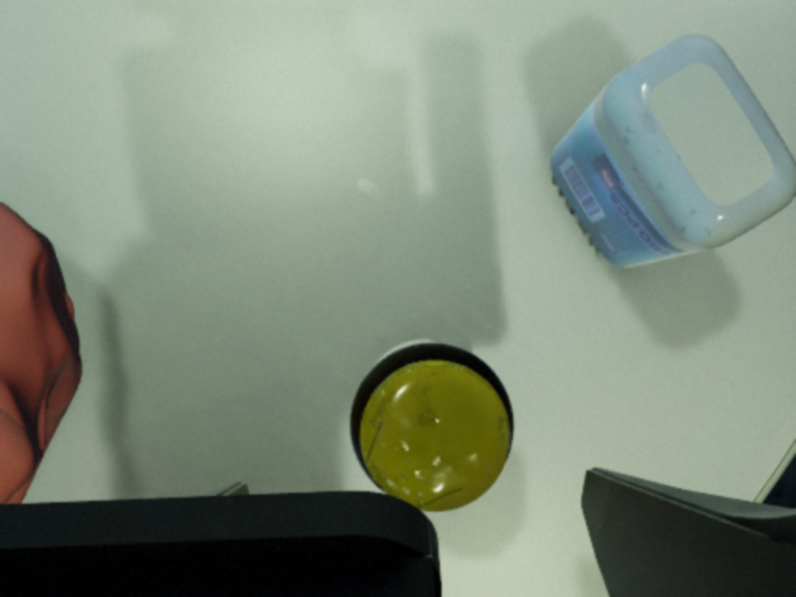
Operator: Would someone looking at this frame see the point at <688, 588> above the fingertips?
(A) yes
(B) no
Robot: (B) no
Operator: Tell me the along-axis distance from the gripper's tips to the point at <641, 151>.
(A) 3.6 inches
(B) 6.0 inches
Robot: (A) 3.6 inches
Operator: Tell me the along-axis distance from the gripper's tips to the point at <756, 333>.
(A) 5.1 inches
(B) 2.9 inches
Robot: (A) 5.1 inches
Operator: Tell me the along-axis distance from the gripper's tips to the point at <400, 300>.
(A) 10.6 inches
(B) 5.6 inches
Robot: (B) 5.6 inches
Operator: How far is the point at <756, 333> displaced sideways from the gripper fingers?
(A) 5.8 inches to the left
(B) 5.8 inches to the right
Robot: (B) 5.8 inches to the right
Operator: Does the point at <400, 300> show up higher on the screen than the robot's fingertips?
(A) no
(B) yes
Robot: (B) yes
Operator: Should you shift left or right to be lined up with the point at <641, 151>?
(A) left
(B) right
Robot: (B) right
